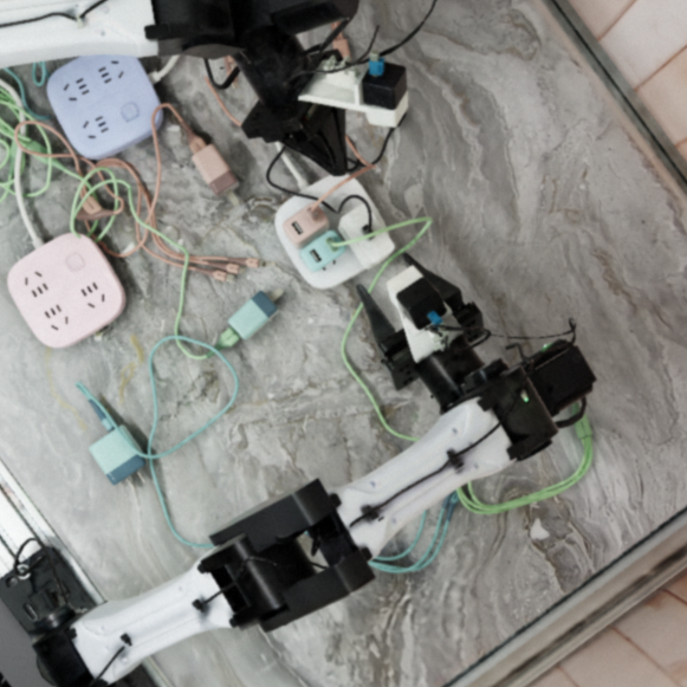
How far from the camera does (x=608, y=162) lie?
56.70 inches

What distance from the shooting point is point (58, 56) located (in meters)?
1.156

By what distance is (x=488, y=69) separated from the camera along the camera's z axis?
4.721 ft

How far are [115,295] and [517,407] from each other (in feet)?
1.426

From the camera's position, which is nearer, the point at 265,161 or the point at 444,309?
the point at 444,309

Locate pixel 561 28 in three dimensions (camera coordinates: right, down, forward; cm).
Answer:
(22.1, -32.0, 144.2)

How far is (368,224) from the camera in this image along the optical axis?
4.419ft

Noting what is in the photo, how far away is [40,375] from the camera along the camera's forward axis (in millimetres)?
1425

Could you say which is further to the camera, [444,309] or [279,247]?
[279,247]

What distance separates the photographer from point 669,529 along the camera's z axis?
1449mm

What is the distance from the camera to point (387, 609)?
142.7 cm

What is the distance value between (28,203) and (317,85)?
359mm

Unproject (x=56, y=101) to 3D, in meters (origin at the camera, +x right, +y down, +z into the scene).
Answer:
(-0.285, -0.240, 1.401)

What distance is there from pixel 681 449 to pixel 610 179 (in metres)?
0.284

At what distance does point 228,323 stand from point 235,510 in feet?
0.619

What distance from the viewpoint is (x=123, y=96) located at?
1402 mm
